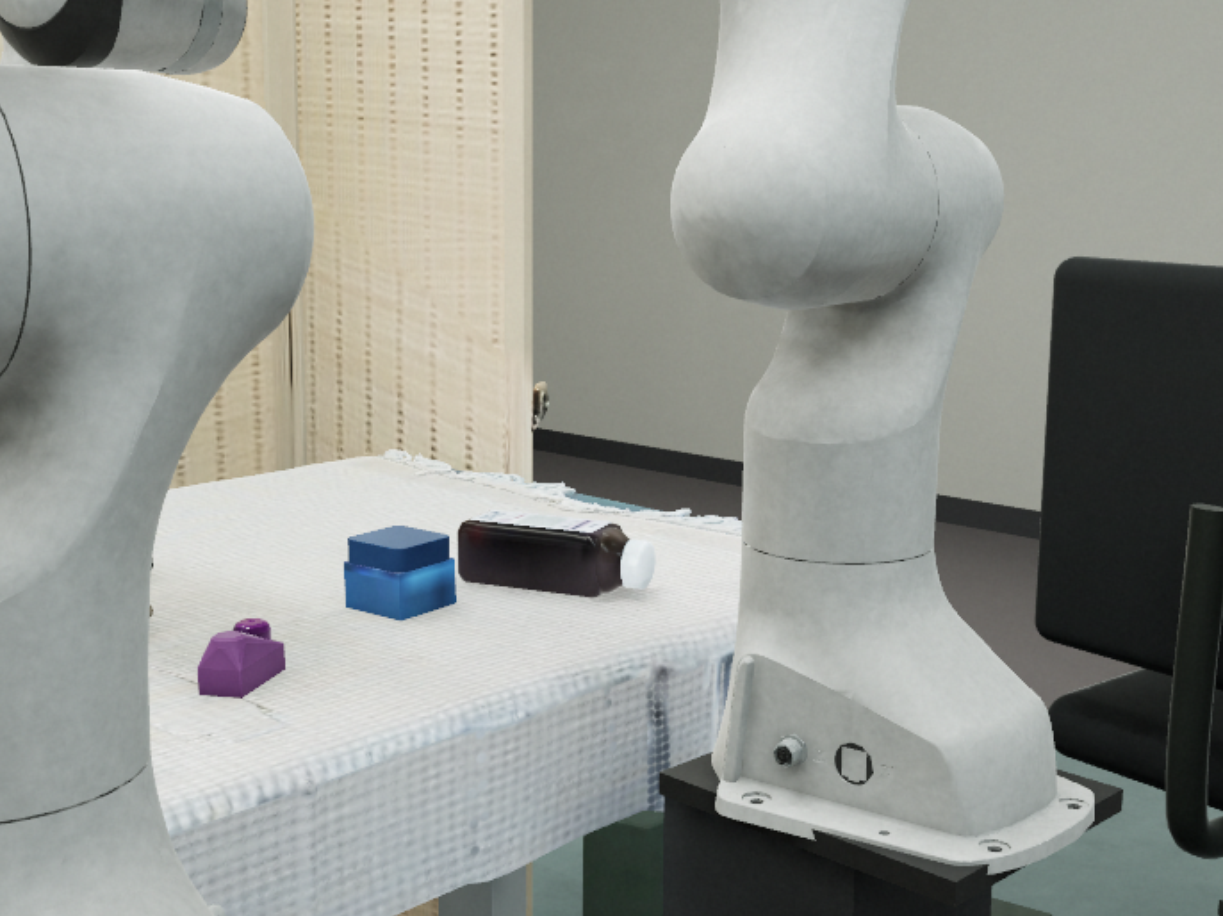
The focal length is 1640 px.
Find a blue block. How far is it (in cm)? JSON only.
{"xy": [375, 572], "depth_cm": 128.6}
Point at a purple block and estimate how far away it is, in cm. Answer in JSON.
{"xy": [246, 662], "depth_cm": 110.2}
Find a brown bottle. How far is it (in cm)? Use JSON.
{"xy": [484, 546], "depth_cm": 136.8}
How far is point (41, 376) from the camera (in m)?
0.547
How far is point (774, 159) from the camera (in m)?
0.796
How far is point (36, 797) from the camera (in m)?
0.544
